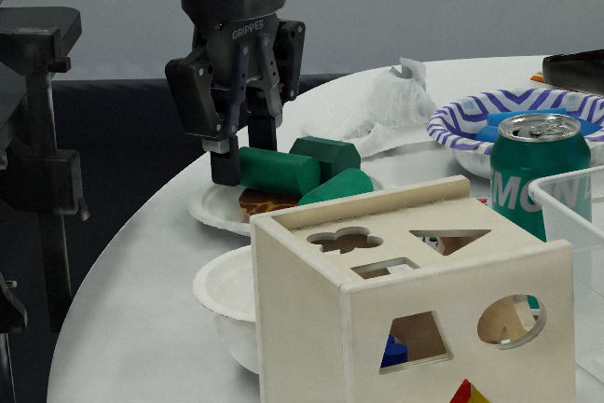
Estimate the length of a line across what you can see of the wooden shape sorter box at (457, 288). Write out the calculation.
Physical size ≈ 19.1 cm
Edges: (253, 288), (573, 288)
Size in pixels = 573 − 253 = 320 px
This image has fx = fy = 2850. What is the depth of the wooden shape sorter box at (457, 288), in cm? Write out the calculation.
Distance = focal length × physical size / size in pixels = 2850 × 19.1 / 320 = 170.1 cm
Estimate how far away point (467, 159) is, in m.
2.111
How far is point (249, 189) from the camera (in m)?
2.079
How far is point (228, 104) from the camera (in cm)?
203.0
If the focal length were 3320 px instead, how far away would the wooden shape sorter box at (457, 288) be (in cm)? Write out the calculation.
Distance = focal length × physical size / size in pixels = 3320 × 19.1 / 320 = 198.2 cm
